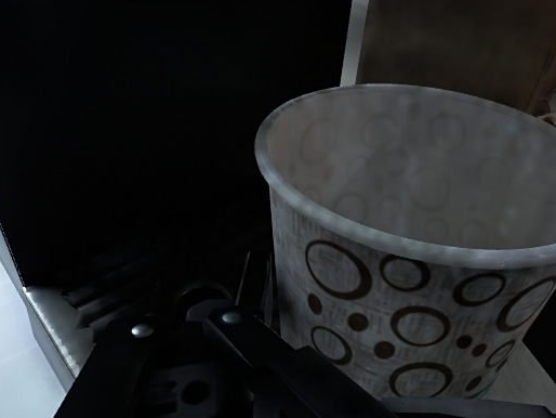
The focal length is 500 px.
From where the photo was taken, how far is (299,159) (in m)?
0.156

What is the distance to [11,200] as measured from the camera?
0.669ft

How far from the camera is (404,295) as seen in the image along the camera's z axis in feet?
0.339

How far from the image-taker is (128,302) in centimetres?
23.0

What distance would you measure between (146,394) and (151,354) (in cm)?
1.1

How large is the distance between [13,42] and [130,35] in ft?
0.142

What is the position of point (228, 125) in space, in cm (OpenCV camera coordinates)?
(-2.6, -4.4, 26.1)

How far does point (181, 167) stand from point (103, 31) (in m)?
0.081

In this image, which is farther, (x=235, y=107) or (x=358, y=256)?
(x=235, y=107)

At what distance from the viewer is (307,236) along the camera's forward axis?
110mm

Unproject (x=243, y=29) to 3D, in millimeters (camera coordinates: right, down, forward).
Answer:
(-16, -85, 234)

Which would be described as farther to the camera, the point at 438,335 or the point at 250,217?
the point at 250,217

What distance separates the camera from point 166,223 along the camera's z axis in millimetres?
270

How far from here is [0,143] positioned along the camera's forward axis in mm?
189

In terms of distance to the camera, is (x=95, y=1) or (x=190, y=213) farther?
(x=190, y=213)

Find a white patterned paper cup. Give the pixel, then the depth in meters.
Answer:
(378,197), 0.180 meters

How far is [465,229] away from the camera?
0.171 m

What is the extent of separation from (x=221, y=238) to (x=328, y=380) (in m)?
0.185
